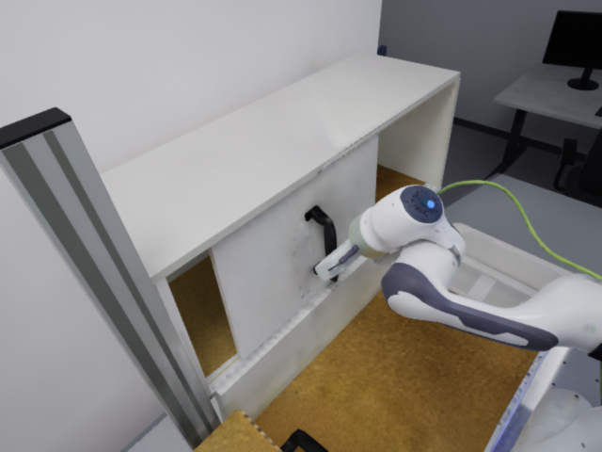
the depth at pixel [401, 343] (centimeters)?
121.6 cm

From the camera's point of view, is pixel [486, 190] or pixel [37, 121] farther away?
pixel [486, 190]

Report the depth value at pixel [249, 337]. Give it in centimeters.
91.8 cm

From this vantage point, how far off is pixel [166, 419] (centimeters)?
130.5 cm

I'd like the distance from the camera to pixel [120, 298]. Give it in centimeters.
57.3 cm

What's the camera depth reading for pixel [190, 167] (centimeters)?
86.5 cm

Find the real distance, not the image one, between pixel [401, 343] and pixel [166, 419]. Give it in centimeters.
77.7 cm

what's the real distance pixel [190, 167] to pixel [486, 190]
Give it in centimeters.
165.3 cm

